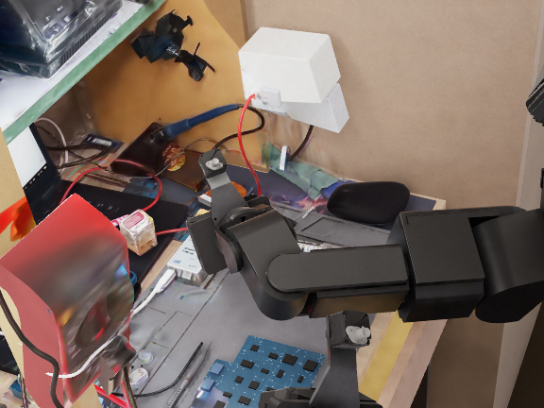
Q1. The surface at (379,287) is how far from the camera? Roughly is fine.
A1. 89 cm

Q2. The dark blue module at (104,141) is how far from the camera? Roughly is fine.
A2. 140 cm

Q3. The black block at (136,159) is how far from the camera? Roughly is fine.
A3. 130 cm

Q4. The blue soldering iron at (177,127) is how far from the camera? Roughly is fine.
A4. 125 cm

